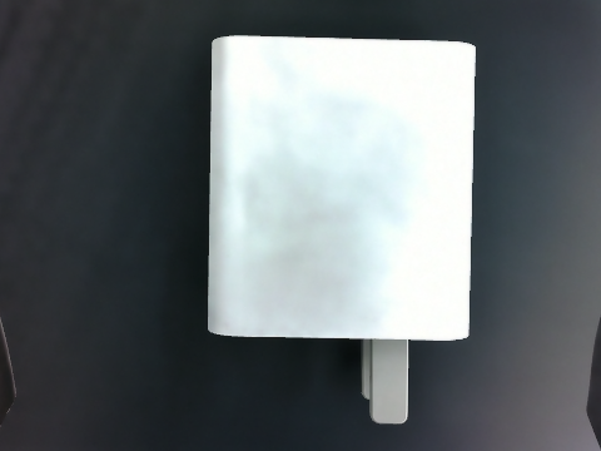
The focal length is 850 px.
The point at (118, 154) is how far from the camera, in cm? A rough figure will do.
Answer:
17 centimeters.
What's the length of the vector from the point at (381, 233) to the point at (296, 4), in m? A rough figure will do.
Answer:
0.05 meters.
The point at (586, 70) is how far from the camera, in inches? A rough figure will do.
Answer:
7 inches.
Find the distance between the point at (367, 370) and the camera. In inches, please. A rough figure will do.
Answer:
6 inches.
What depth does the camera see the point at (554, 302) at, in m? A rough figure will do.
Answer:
0.17 meters.
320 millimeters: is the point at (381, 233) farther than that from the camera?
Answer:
No.
